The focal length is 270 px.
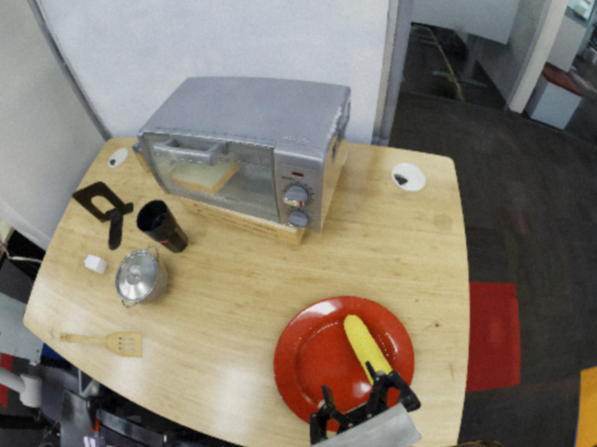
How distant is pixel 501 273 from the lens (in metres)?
1.29

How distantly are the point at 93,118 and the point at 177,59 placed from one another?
19.19 inches

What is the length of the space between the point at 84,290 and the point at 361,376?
0.71 metres

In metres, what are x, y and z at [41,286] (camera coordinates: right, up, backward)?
(-0.809, -0.195, -0.568)

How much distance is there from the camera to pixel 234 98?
0.47m

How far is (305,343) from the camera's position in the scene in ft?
1.56

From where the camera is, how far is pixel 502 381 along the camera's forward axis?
989 millimetres

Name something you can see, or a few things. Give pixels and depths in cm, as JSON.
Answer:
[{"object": "grey toaster oven", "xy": [219, 153], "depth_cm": 40.9}, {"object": "black bookend", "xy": [116, 215], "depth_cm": 66.5}, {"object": "wooden slotted stand", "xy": [236, 220], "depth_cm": 57.9}, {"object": "black cup", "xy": [167, 234], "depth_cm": 50.9}, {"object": "wooden slotted spatula", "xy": [108, 343], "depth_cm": 48.0}, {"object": "white grommet cover", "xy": [409, 175], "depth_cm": 64.7}]

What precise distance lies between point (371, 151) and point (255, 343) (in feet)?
1.80

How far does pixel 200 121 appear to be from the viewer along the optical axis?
0.44 m

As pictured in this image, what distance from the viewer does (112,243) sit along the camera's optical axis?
62.0 centimetres

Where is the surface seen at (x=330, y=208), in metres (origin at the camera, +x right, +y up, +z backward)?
(0.074, 0.033, -0.619)

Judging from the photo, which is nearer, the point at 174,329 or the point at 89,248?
the point at 174,329

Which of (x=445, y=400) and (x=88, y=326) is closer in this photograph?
(x=445, y=400)

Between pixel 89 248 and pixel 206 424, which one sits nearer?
pixel 206 424

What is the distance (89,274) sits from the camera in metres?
0.58

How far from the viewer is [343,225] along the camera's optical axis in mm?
595

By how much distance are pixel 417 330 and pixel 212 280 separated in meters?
0.43
